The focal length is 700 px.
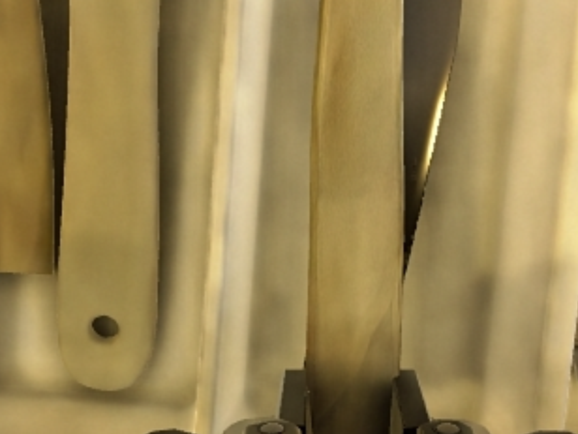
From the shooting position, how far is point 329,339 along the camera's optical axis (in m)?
0.168

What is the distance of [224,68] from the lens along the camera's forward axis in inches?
7.40

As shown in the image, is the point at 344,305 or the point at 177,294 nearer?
the point at 344,305

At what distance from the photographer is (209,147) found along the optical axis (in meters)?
0.232

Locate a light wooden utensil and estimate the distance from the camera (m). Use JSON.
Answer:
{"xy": [365, 115], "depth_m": 0.166}

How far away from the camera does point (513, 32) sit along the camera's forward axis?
0.223 m

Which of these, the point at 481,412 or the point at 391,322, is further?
the point at 481,412

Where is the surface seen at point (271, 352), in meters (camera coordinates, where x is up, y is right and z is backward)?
(-0.046, -0.006, -0.238)

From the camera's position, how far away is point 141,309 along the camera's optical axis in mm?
230

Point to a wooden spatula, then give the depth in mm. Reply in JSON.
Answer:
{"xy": [10, 228], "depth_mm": 228}

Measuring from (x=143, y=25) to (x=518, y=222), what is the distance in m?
0.127

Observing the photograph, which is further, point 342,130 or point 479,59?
point 479,59

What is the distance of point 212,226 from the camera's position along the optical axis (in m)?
0.192

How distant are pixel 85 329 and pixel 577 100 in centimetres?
16.5

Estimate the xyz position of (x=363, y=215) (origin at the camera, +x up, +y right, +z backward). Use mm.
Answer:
(0, 18, -168)

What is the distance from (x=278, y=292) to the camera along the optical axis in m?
0.236

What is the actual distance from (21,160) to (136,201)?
3.8 centimetres

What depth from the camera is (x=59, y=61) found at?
233 millimetres

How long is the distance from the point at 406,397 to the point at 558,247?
0.202 ft
